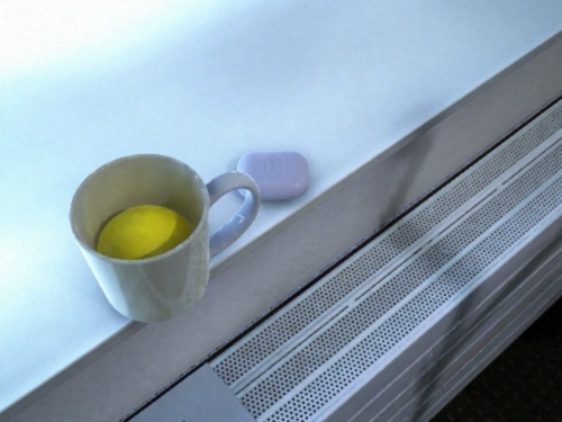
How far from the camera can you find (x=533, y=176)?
0.827 metres

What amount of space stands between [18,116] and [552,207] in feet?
1.930

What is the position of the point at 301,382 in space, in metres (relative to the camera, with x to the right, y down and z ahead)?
(0.020, 0.165, 0.663)

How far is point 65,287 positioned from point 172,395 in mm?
178

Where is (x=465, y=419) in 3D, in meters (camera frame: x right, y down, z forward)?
(0.337, 0.379, 1.249)

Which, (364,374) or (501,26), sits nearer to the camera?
(364,374)

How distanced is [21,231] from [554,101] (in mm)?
692

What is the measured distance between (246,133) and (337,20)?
0.192 m

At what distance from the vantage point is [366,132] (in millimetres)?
637

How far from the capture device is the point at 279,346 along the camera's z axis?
2.253 feet

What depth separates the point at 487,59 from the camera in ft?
2.298

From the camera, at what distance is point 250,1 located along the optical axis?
2.494 ft

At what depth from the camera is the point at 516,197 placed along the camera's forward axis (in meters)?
0.805

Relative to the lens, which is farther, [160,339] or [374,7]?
[374,7]

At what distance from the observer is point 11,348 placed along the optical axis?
50.4 cm

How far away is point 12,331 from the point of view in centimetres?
51.2
